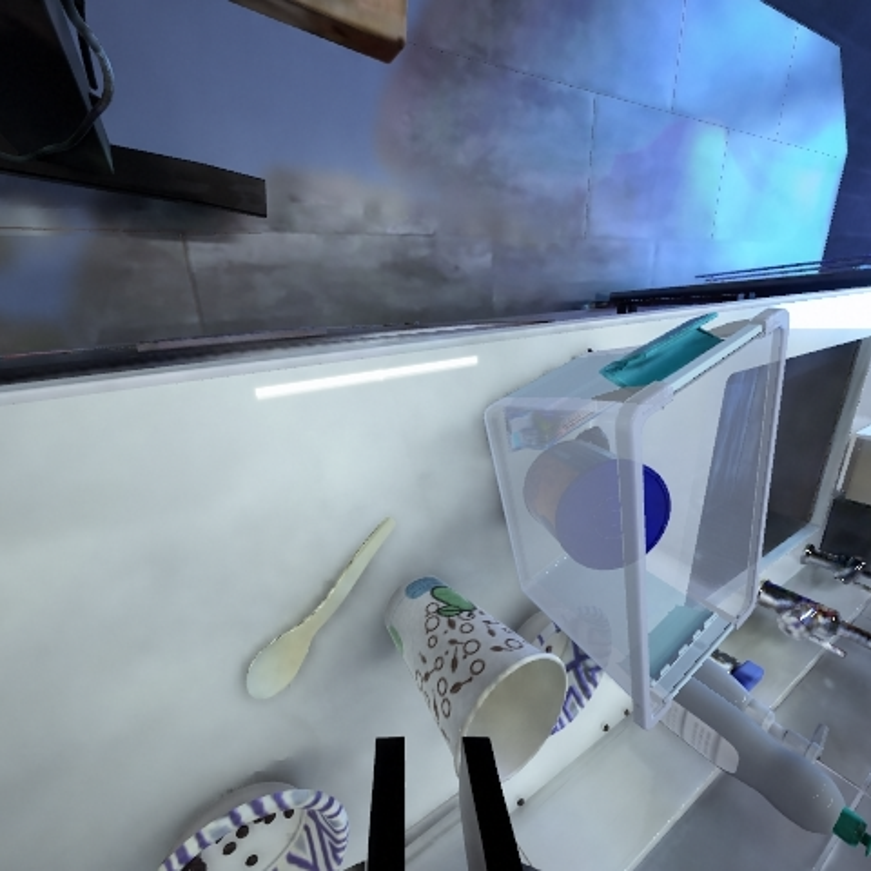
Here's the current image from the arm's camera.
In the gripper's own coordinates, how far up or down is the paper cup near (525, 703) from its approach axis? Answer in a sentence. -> Move the gripper 13.3 cm down.
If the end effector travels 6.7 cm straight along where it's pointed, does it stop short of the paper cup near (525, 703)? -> Yep
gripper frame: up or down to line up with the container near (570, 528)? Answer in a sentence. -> Go down.
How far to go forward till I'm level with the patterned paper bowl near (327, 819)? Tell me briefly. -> Something like 14.1 cm.
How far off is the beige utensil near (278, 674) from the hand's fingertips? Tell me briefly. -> Around 21.1 cm, I'd say.
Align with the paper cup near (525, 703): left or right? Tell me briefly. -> Right, judging by the image.
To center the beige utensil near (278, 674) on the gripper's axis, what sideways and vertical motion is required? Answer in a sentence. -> Move 9.2 cm left and 11.7 cm down.
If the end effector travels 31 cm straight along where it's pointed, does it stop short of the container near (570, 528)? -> Nope
